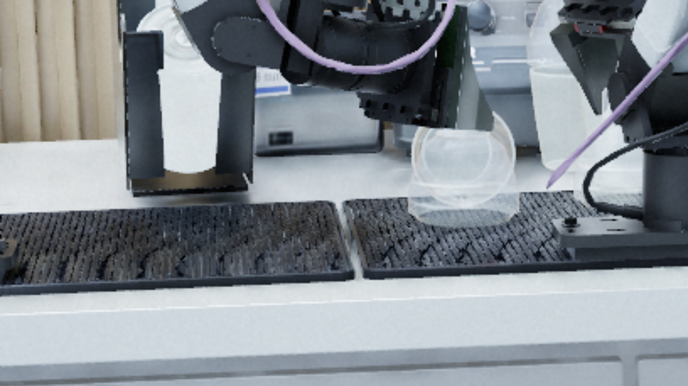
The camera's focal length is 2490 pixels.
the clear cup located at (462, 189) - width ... 0.09 m
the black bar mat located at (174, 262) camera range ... 1.96 m
